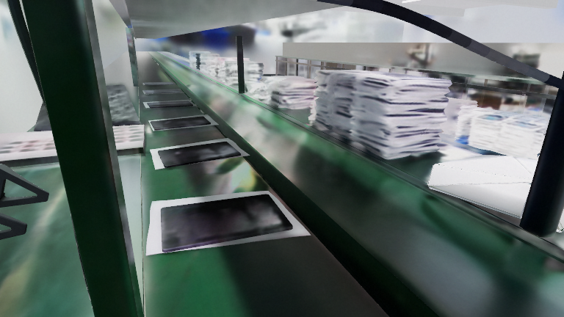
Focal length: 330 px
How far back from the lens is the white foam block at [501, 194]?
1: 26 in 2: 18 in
1
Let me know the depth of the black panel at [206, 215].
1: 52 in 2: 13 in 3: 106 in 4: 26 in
4
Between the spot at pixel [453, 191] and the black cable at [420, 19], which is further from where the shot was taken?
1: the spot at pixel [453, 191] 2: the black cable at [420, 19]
1
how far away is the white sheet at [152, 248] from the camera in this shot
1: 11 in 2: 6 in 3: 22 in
3
